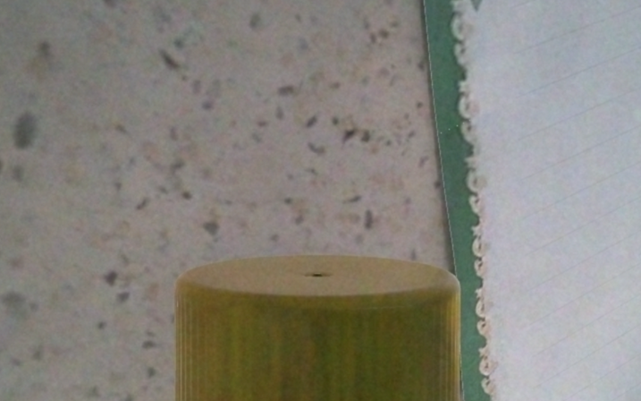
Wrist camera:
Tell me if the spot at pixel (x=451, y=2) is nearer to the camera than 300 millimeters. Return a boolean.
True
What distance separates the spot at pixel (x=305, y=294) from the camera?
66 millimeters.
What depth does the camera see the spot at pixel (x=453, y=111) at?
180 millimeters.
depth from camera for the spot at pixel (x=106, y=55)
140 millimeters.
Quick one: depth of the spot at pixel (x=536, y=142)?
196 millimeters.
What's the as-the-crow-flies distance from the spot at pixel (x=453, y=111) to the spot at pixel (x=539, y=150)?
29 millimeters.
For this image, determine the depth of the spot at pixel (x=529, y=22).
185 millimeters.
